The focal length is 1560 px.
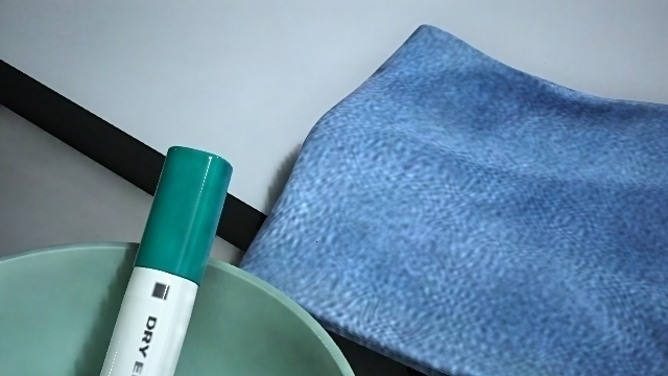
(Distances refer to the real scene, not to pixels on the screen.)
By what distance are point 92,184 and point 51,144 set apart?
28mm

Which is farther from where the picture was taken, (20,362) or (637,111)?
(637,111)

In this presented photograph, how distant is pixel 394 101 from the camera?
52.9 centimetres

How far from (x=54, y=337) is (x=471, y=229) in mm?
133

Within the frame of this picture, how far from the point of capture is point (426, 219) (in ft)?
1.60

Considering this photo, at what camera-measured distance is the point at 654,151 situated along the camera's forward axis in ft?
1.71

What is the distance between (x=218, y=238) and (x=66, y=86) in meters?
0.09

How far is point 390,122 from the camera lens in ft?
1.70

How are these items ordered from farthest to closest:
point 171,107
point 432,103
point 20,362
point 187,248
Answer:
point 171,107 → point 432,103 → point 20,362 → point 187,248

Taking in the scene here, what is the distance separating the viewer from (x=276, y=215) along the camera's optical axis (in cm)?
50.2

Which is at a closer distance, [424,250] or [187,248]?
[187,248]

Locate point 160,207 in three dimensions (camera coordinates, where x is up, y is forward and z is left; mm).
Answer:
(-5, 414, 46)

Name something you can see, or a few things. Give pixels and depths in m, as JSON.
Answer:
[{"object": "marker", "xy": [157, 334], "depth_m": 0.405}]

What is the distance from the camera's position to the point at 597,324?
46.5 centimetres

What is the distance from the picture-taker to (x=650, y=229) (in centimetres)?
49.6

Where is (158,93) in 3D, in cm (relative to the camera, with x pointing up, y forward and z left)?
(3.5, 57.8, 6.5)

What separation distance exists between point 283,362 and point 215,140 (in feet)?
0.50

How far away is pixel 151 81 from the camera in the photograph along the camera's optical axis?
1.913 ft
